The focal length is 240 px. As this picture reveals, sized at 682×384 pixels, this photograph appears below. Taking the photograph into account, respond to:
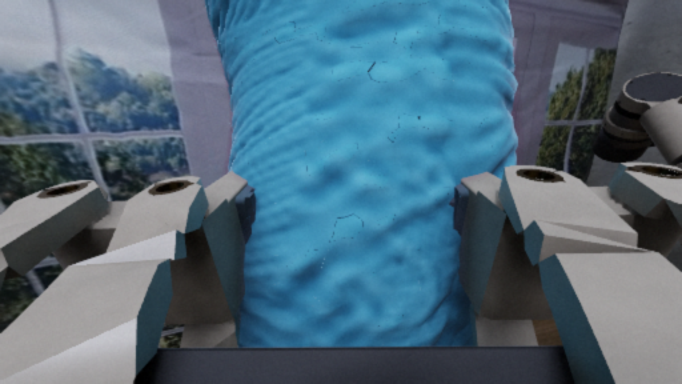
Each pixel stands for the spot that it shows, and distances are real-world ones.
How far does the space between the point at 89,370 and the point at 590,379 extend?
31 mm

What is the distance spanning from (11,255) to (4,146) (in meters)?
0.555

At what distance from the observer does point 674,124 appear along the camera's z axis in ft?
0.876

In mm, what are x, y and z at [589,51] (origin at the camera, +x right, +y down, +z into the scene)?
(688, -389, 674)

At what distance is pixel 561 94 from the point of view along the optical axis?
67.5 centimetres

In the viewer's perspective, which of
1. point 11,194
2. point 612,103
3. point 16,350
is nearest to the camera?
point 16,350

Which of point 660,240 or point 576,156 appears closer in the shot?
point 660,240

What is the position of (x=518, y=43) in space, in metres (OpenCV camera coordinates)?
(0.426, -0.356, 0.583)

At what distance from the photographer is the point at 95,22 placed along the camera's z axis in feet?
1.127

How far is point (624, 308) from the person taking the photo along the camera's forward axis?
0.65 inches

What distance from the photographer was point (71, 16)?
1.098 feet

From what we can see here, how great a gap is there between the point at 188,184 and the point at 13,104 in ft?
1.745

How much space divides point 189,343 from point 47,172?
0.536m

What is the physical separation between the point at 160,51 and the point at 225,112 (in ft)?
0.396

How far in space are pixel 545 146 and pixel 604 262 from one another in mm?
904

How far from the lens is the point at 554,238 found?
0.024 meters

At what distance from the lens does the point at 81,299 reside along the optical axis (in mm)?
19

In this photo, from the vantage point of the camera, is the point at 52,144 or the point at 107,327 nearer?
the point at 107,327

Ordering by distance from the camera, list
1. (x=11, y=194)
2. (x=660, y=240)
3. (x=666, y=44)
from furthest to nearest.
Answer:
(x=666, y=44) > (x=11, y=194) > (x=660, y=240)

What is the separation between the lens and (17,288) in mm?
403

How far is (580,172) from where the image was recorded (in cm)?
75.6

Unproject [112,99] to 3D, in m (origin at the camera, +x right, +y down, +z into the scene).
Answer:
(-0.345, -0.140, 0.368)

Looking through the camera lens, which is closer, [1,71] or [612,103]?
[1,71]
